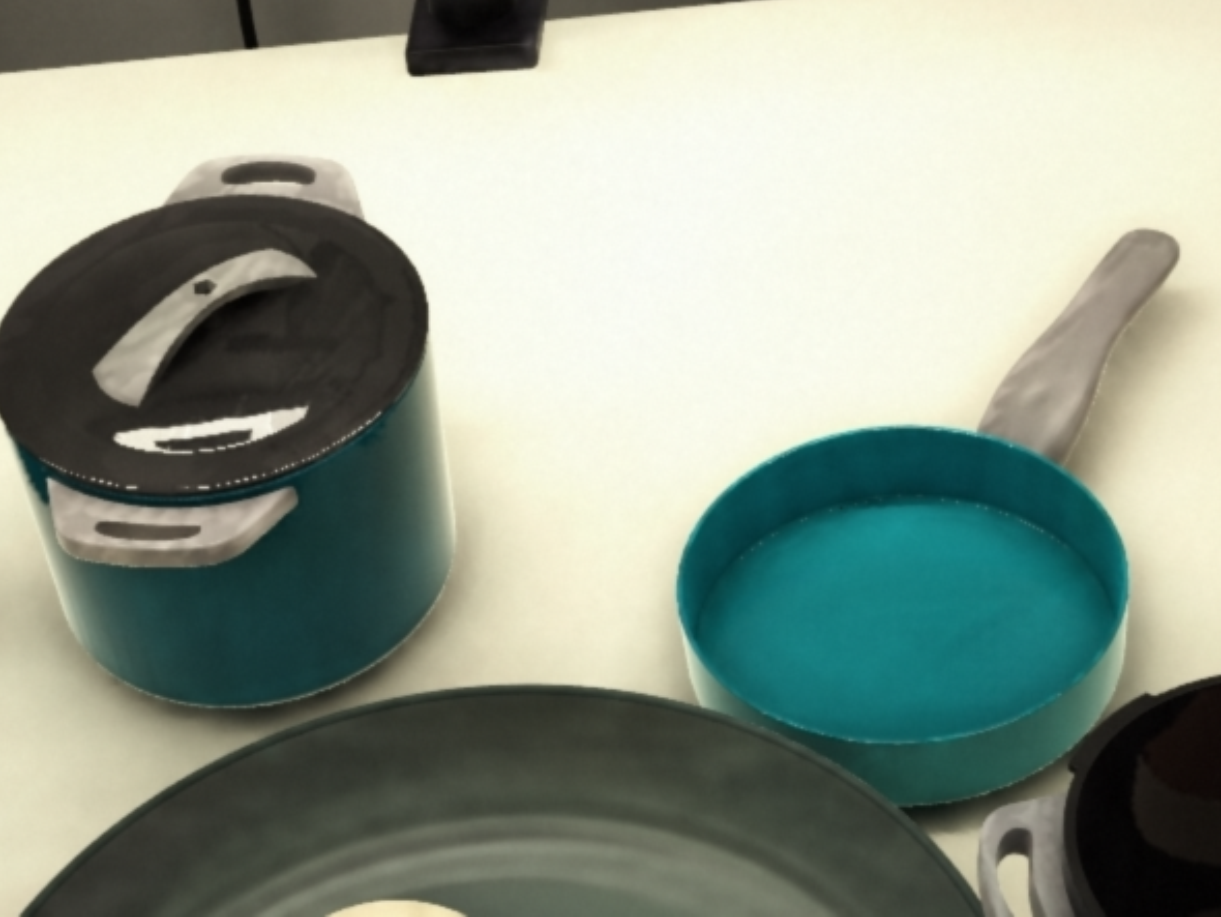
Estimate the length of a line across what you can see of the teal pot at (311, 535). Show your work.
Actual size ≈ 10.4 cm
Edge pixels: (55, 583), (450, 493)
Size in the image = √((450 − 55)² + (583 − 493)²) = 405 px
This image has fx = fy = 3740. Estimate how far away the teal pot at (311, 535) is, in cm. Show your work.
Depth = focal length × actual size ÷ size in the image = 3740 × 10.4 ÷ 405 = 96.0 cm
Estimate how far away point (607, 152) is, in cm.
112.3
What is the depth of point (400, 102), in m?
1.15
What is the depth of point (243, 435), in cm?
91.9
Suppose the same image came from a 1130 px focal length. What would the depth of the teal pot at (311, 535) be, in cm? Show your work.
Depth = focal length × actual size ÷ size in the image = 1130 × 10.4 ÷ 405 = 29.0 cm
